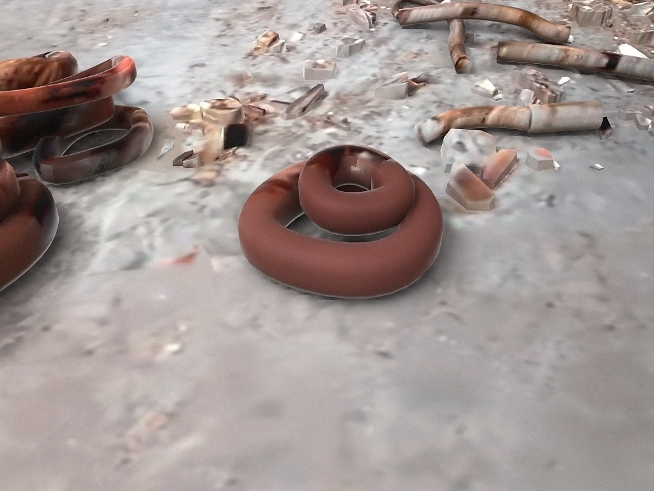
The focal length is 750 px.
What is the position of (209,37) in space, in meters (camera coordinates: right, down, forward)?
(-0.043, -0.076, 0.274)

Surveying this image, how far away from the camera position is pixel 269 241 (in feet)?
0.542

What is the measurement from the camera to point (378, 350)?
15.6cm

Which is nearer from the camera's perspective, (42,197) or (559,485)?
(559,485)

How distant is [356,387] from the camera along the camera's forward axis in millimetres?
149

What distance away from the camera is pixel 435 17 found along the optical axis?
10.65 inches

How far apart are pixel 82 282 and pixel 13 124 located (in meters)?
0.059

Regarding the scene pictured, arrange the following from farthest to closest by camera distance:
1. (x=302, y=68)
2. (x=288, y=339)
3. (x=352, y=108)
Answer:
(x=302, y=68)
(x=352, y=108)
(x=288, y=339)

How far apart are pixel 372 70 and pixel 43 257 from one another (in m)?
0.126

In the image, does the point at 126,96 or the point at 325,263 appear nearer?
the point at 325,263

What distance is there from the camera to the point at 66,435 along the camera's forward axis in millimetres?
141

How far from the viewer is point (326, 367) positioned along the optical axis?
153 mm

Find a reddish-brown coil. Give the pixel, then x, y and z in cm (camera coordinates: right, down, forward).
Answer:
[308,187], at (-0.4, -1.3, 17.2)

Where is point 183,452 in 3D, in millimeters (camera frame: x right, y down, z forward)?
(-26, 38, 138)

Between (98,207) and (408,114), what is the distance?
9.6cm

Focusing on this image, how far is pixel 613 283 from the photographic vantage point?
17.0 centimetres

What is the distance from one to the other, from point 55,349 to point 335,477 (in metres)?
0.067

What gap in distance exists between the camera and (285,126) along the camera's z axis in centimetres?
22.5
